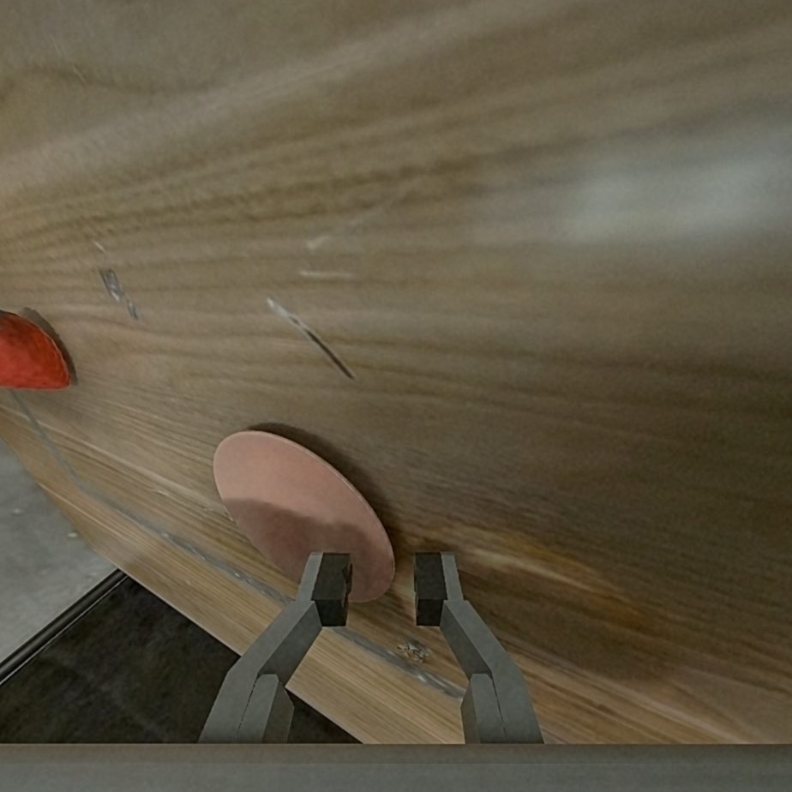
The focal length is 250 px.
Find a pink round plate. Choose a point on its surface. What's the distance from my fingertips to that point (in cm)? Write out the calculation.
Where the fingertips would meet: pixel (383, 557), depth ≈ 10.2 cm
Pink round plate: pixel (294, 481), depth ≈ 11.4 cm
Forward = object depth - fingertip depth = 11.4 - 10.2 = 1.2 cm
Right of the fingertips ≈ -4.0 cm
Down from the fingertips ≈ -2.7 cm
Total distance = √(forward² + right² + down²) = √(1.2² + (-4.0)² + (-2.7)²) = 5.0 cm
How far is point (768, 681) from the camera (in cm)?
7.2
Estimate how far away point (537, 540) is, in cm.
8.2
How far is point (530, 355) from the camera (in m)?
0.061
